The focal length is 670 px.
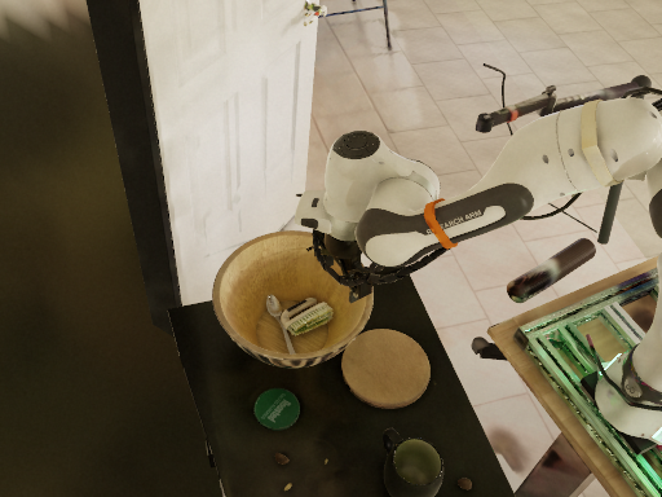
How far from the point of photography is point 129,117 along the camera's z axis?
5.129 ft

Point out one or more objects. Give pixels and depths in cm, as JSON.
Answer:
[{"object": "green lid", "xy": [281, 408], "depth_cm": 130.0}, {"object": "white brush", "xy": [318, 312], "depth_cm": 138.6}, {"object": "round tan board", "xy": [379, 368], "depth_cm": 136.9}, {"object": "metal spoon", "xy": [272, 300], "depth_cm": 143.5}, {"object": "dark mug", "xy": [420, 479], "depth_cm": 122.3}]

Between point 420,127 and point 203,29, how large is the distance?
64.87 inches

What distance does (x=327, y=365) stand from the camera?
137.5cm

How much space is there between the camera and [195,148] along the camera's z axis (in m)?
1.786

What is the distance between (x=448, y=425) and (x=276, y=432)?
335 millimetres

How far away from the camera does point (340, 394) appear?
1.335 m

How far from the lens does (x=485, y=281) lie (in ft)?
8.221

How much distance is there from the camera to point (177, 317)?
4.673ft

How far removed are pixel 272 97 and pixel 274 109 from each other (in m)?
0.056

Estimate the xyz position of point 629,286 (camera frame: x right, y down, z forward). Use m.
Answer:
(0.689, 0.088, 1.547)

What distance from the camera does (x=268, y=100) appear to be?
6.646ft

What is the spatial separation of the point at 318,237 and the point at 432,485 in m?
0.473

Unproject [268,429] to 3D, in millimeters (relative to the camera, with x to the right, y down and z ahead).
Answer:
(-119, 343, 1274)

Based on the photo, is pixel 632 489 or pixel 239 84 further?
pixel 239 84

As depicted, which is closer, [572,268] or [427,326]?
[427,326]

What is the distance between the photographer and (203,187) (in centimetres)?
191.4

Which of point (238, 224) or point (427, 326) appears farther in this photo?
point (238, 224)
